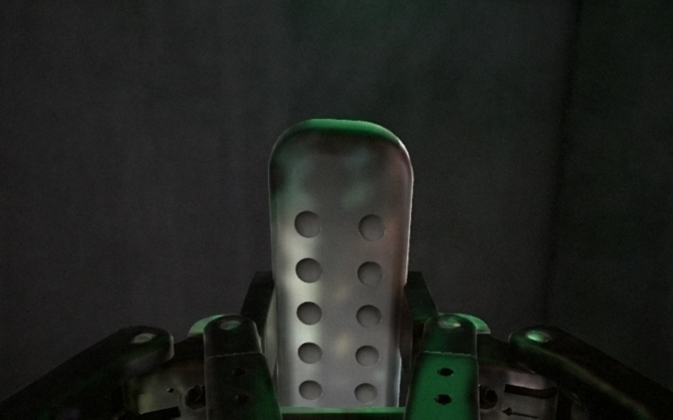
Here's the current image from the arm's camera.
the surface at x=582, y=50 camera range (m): 0.304
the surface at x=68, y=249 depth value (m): 0.307
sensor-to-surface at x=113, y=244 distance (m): 0.309
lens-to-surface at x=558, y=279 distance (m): 0.340
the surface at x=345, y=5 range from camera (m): 0.290
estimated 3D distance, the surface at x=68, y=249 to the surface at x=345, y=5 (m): 0.184
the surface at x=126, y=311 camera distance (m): 0.321
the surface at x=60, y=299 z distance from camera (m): 0.314
